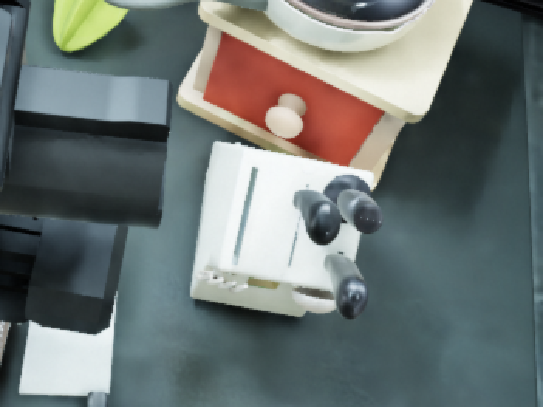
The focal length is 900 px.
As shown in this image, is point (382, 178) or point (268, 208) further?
point (382, 178)

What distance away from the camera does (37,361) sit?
51.8cm

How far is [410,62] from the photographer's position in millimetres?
544

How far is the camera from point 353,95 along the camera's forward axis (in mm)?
535

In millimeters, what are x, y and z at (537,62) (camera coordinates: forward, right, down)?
(717, 211, -112)

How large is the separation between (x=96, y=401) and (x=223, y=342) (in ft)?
0.29

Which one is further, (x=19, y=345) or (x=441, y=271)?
(x=441, y=271)

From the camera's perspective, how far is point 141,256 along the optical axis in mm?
566

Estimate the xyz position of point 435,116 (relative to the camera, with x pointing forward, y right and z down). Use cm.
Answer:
(66.8, 12.2, -6.4)

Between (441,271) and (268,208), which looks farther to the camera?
(441,271)

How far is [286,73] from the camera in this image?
554 millimetres

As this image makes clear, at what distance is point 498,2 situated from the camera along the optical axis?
28.68 inches

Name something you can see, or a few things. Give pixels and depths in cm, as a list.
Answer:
- toy knife (356,288): 41.3 cm
- toy cleaver (59,370): 51.7 cm

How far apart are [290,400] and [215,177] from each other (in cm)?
14.3

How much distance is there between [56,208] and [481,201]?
1.296ft

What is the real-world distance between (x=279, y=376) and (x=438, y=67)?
21.3cm

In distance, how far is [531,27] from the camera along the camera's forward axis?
2.401ft

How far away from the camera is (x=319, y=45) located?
0.52 m
